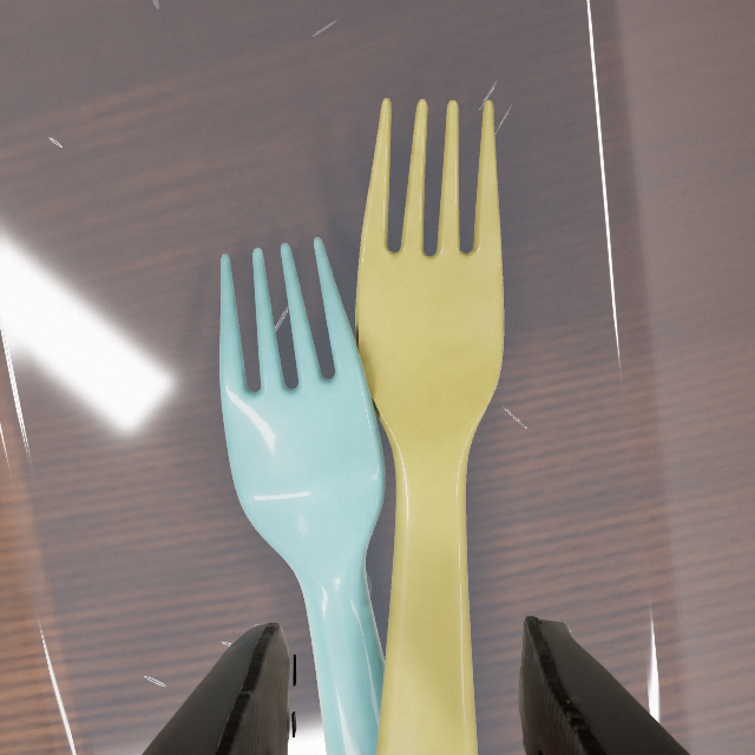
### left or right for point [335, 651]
left

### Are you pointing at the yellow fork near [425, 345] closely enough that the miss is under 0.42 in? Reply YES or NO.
NO

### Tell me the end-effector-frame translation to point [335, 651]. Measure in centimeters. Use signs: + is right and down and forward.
-1.1, 3.0, 3.2

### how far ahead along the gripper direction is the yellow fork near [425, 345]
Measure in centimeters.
5.1

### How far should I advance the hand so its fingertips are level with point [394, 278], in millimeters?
54

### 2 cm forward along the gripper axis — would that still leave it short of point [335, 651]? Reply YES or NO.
YES

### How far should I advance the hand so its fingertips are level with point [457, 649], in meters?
0.027

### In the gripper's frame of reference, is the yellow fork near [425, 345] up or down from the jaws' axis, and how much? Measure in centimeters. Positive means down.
-2.1

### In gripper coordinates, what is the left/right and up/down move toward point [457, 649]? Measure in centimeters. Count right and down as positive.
1.0, 2.4

